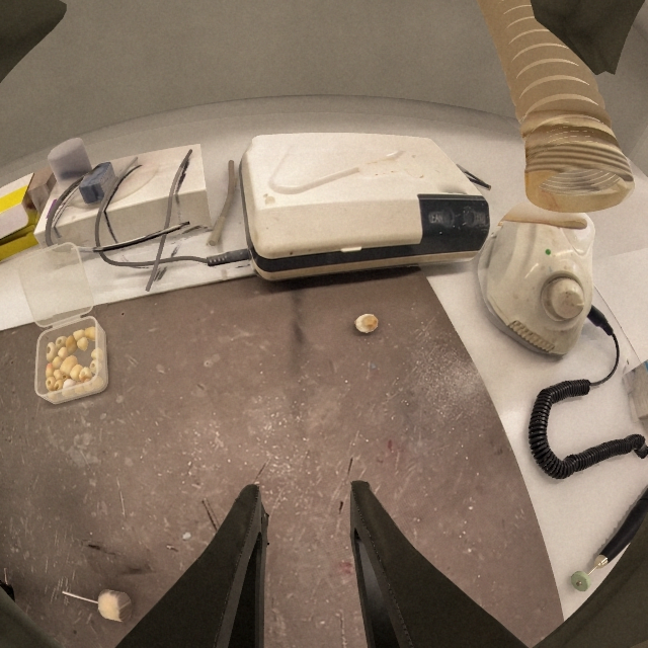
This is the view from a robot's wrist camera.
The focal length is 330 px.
measured distance the grey cable located at (70, 187) to the black coiled handpiece cord located at (548, 466) ... 45.7 centimetres
point (394, 196) range from camera ... 23.0 centimetres
depth reading for the black coiled handpiece cord located at (548, 466) ... 19.1 centimetres
the rounded white machine located at (534, 296) to the black rotary handpiece located at (632, 521) dist ... 22.3 centimetres
farthest of the grey cable located at (70, 187) and point (535, 537) ... the grey cable located at (70, 187)
